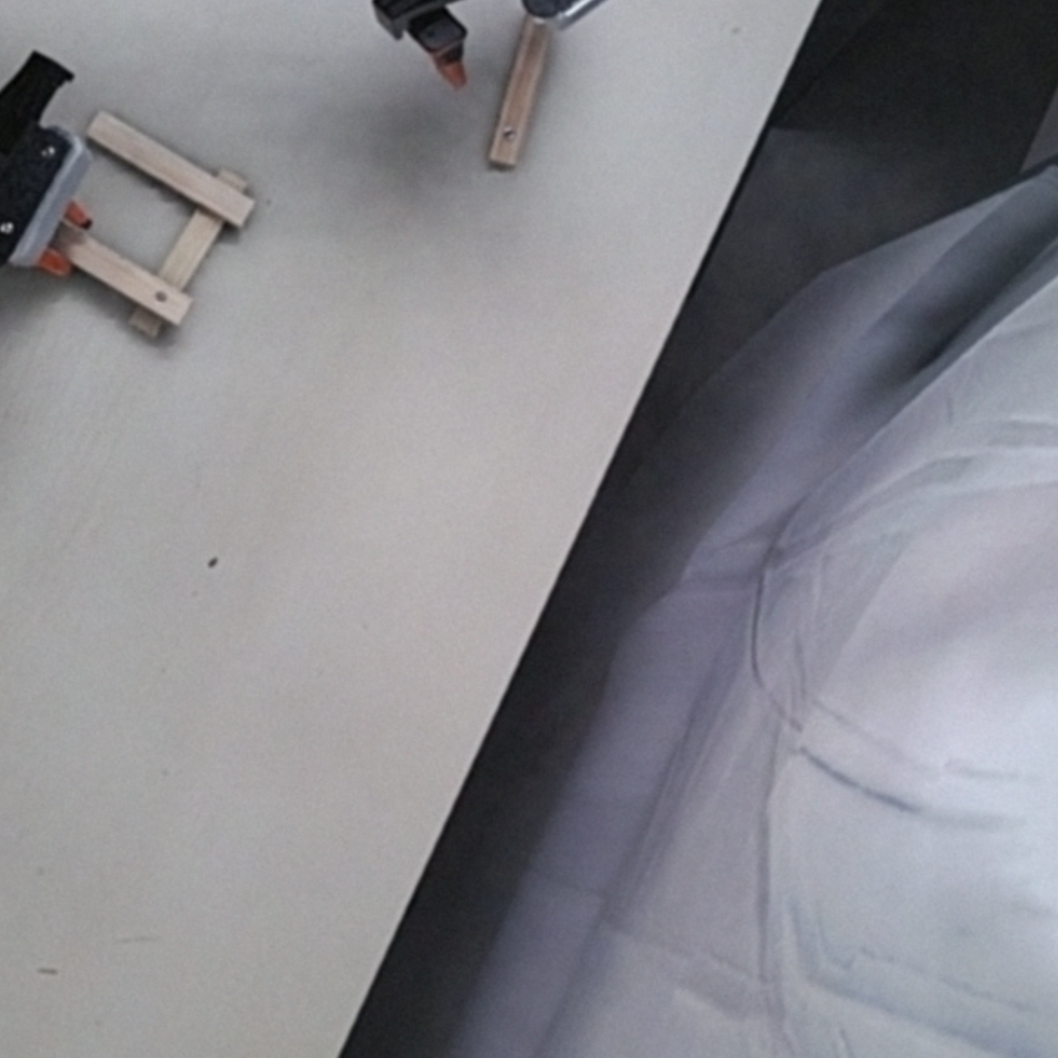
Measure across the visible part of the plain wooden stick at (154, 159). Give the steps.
Physical span ≈ 10.9 cm
Edge pixels: (92, 122), (247, 215)
Apparent span = sqrt((247 - 92)^2 + (215 - 122)^2) = 181 px
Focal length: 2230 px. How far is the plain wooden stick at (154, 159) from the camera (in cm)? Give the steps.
Distance = focal length * physical span / apparent span = 2230 * 10.9 / 181 = 134.3 cm
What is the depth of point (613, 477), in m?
2.147
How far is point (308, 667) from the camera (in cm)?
135.1
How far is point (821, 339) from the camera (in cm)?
183.4
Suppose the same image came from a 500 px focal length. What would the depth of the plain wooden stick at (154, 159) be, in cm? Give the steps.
Distance = focal length * physical span / apparent span = 500 * 10.9 / 181 = 30.1 cm
